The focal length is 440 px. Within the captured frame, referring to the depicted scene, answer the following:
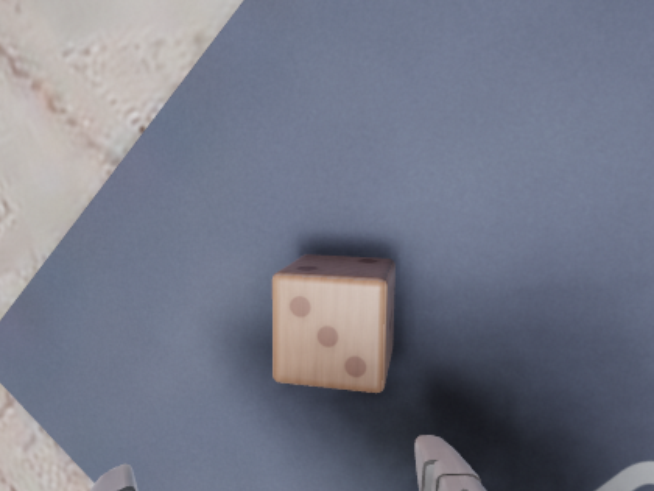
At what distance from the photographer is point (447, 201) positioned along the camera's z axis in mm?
127

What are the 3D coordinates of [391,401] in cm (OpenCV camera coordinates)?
(2.1, 4.9, 14.0)

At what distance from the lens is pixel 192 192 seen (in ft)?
0.47

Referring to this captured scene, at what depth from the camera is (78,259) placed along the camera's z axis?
6.24 inches

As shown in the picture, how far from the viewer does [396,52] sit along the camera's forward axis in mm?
124

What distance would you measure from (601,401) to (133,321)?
0.15 m

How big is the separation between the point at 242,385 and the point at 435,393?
0.06m

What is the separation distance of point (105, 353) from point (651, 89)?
189mm

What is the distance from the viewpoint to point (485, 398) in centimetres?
13.4

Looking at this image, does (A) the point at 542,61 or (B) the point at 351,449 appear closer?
(A) the point at 542,61

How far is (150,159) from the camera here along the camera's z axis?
14.6 centimetres

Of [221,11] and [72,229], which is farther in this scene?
[72,229]

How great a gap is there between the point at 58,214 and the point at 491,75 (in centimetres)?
15.2

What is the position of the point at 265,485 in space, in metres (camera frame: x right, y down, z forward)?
(-0.021, 0.082, 0.155)

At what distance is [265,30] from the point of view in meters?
0.13

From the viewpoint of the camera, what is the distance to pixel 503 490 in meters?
0.14

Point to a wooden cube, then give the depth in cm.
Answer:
(337,301), 10.8 cm

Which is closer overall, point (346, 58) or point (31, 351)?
point (346, 58)
